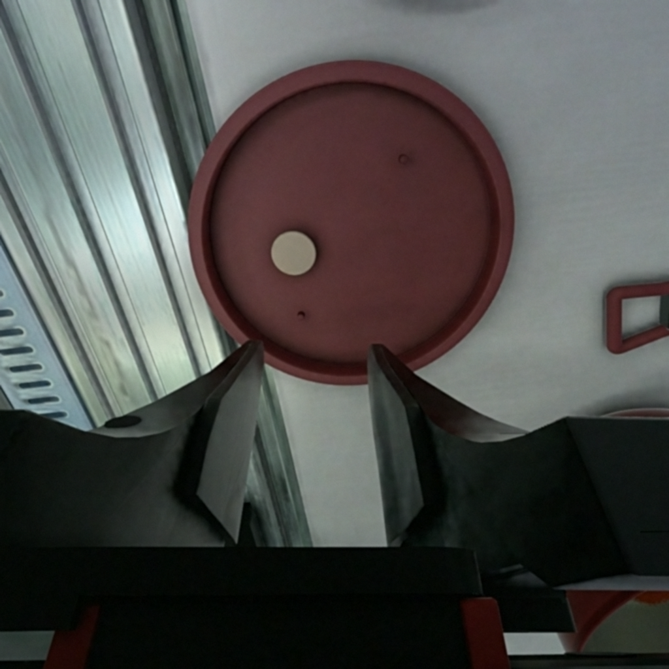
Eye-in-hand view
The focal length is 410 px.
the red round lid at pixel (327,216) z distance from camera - 191 mm
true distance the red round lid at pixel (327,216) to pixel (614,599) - 211 mm
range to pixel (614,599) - 177 mm
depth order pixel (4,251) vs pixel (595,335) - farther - Pixel (595,335)
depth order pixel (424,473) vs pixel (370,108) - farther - Pixel (370,108)
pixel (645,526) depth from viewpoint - 33 mm
